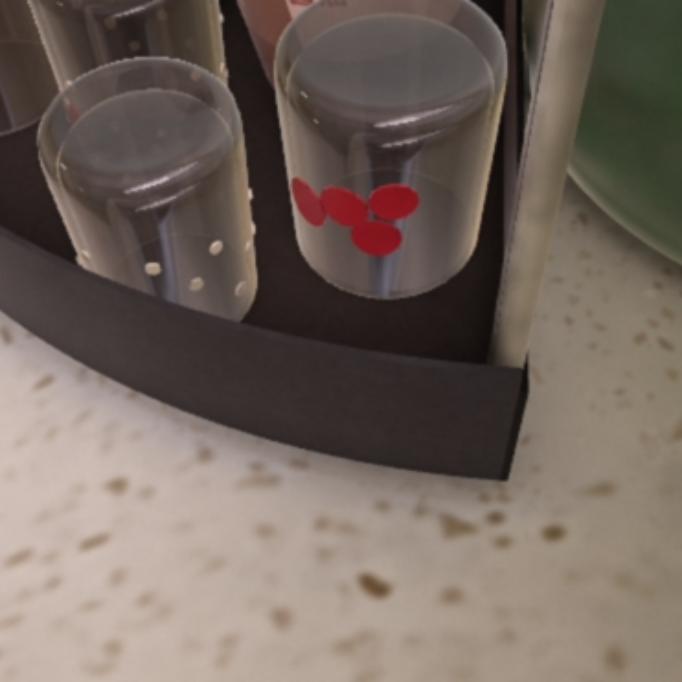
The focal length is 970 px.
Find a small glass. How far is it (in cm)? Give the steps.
Pixel: (370, 219)
Endpoints: (283, 139), (496, 139)
Apparent span = 496 - 283 = 213 px
True span ~ 5.0 cm
Distance = focal length * true span / apparent span = 970 * 5.0 / 213 = 22.8 cm
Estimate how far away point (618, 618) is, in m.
0.216
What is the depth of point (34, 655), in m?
0.221
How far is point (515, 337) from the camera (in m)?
0.192
